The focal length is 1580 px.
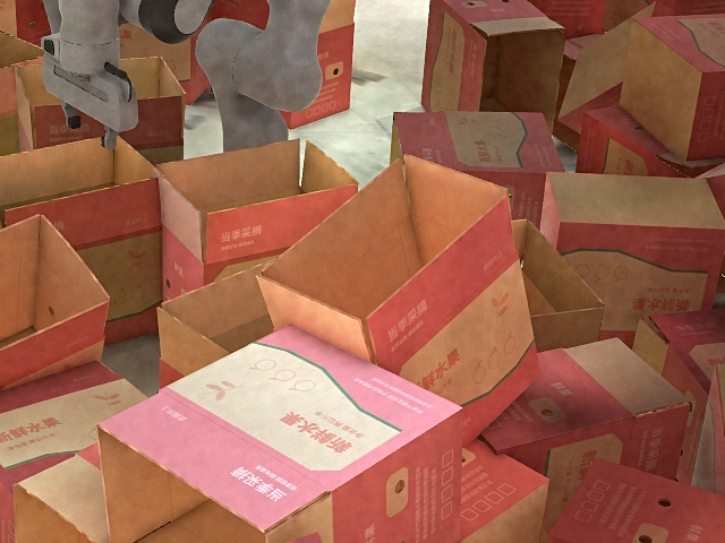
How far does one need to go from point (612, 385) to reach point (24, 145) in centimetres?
121.9

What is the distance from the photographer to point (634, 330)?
2.45 meters

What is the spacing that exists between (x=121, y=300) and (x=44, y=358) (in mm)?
410

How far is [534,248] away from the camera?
2337 mm

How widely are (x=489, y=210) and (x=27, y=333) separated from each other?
0.86 metres

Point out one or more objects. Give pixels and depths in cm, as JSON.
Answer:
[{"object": "empty red carton", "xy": [421, 273], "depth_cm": 172.0}]

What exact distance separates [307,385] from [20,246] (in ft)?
2.10

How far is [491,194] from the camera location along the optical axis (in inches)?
72.04

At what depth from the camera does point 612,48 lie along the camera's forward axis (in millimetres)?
2953

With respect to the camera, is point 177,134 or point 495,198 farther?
point 177,134

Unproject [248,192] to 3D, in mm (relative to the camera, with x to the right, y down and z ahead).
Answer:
(-183, -126, 2534)

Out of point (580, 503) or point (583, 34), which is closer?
point (580, 503)

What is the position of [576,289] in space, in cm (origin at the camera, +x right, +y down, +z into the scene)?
(30.0, 2.5, 221.8)

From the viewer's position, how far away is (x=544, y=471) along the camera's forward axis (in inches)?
75.96

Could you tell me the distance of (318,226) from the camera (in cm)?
182.5

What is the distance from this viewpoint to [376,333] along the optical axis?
5.553 ft

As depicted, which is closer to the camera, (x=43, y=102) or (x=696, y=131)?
(x=696, y=131)

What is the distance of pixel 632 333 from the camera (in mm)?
2452
